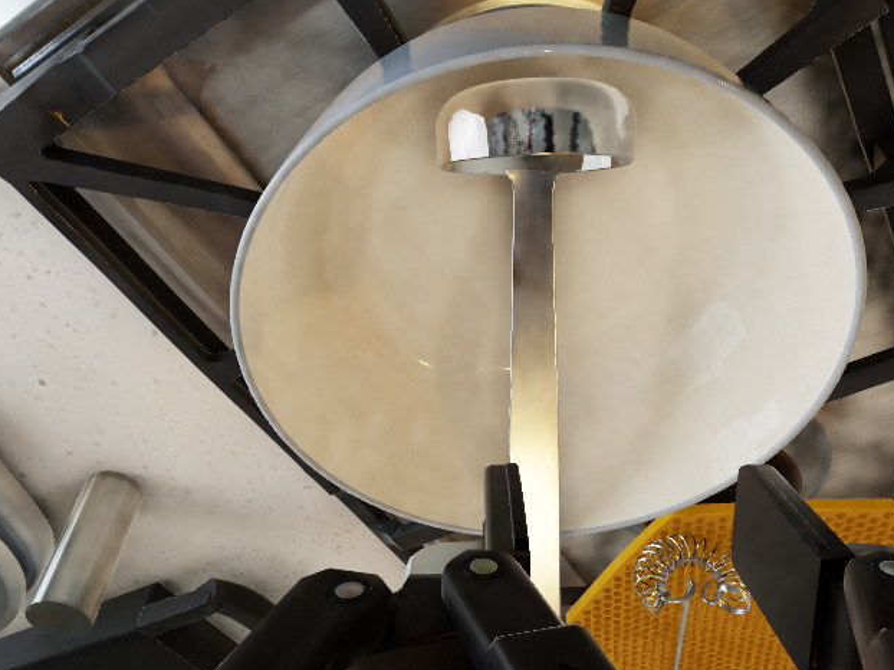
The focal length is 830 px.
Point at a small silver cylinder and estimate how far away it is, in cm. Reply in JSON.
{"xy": [81, 583], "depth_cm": 40.3}
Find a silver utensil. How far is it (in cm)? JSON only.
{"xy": [525, 148], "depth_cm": 21.3}
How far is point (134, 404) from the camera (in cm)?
42.2
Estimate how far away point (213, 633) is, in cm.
53.8
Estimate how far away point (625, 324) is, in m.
0.315
